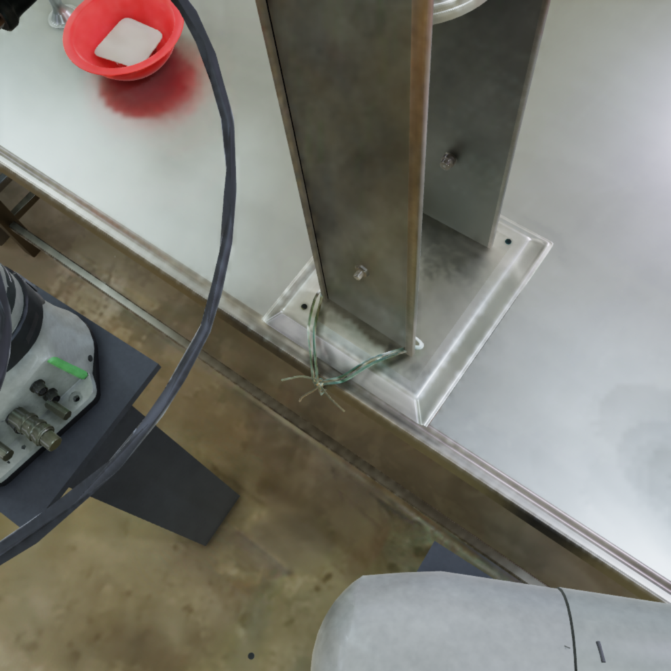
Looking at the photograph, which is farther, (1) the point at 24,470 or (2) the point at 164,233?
(2) the point at 164,233

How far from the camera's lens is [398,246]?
1.976ft

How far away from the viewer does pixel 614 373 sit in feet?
2.590

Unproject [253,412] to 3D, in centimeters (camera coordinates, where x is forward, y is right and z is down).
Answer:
(164.9, -19.4, 18.3)

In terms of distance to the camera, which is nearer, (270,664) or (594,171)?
(594,171)

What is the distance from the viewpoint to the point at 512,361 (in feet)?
2.645

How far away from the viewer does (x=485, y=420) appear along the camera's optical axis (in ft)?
2.565

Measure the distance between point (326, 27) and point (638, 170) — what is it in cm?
61.4

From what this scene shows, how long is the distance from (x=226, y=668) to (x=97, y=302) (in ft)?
3.100

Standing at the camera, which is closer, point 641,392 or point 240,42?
point 641,392

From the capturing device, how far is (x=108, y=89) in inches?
40.42

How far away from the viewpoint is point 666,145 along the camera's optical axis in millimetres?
903

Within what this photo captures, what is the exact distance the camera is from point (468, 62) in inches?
23.96

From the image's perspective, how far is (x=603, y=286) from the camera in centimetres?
83.3

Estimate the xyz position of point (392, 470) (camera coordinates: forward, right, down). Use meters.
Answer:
(1.565, 0.129, 0.305)

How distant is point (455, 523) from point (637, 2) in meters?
0.948

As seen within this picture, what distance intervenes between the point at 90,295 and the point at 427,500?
100.9cm
